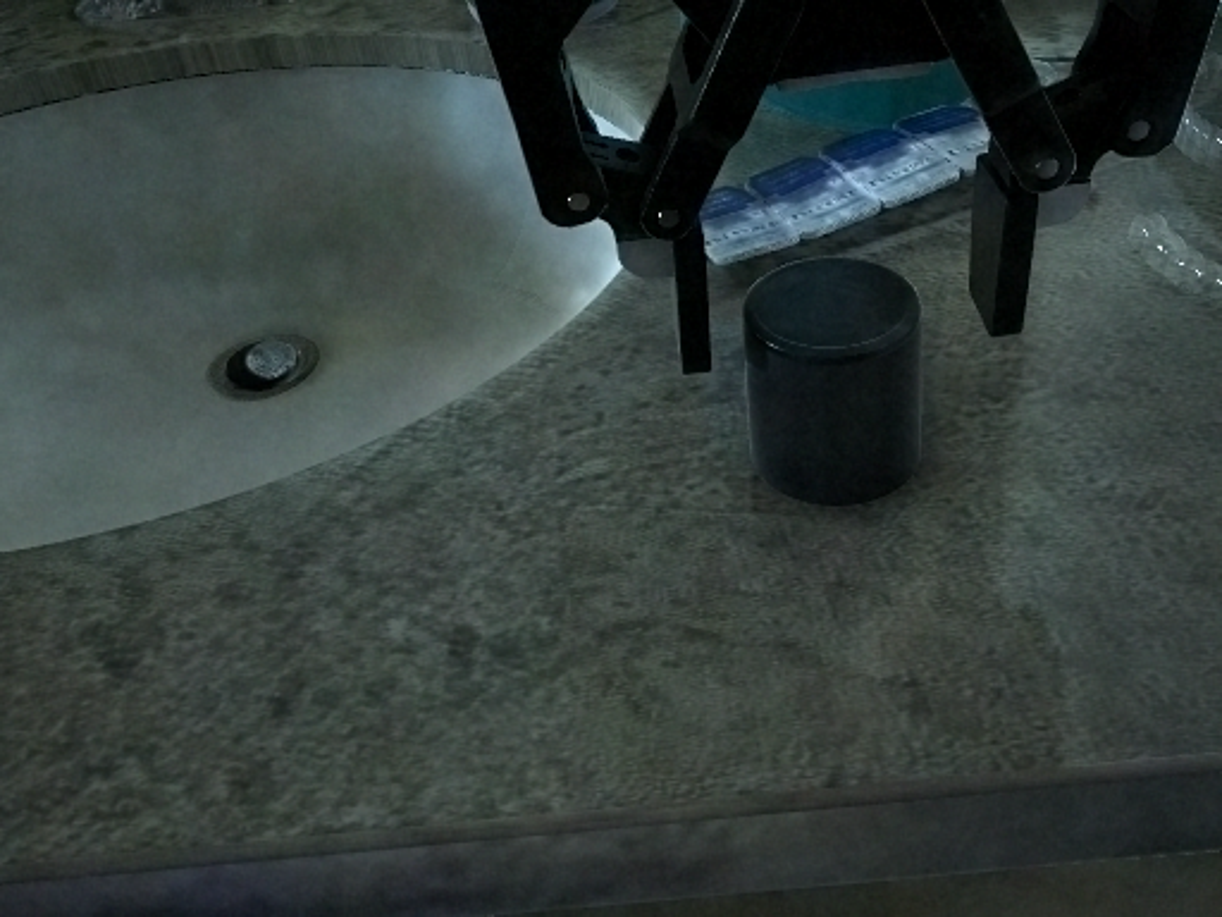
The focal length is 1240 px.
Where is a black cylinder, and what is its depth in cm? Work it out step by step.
Position in the image: (829, 373)
Opposite edges: (831, 257), (831, 505)
Size in pixels = 505 - 257 = 248 px
Physical size ≈ 6.1 cm
Depth = focal length · physical size / size in pixels = 1240 · 6.1 / 248 = 30.5 cm
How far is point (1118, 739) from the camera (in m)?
0.246
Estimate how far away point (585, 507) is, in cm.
31.5
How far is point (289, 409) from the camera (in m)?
0.610
